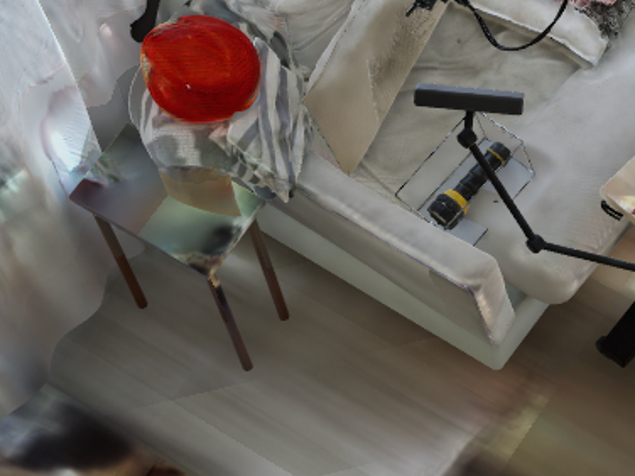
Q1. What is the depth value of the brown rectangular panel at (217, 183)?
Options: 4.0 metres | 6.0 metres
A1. 4.0 metres

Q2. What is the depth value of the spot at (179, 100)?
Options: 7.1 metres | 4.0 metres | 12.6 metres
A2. 4.0 metres

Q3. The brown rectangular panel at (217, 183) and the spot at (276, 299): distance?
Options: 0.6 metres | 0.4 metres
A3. 0.6 metres

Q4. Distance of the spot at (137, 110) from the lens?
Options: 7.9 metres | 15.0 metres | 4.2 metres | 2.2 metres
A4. 4.2 metres

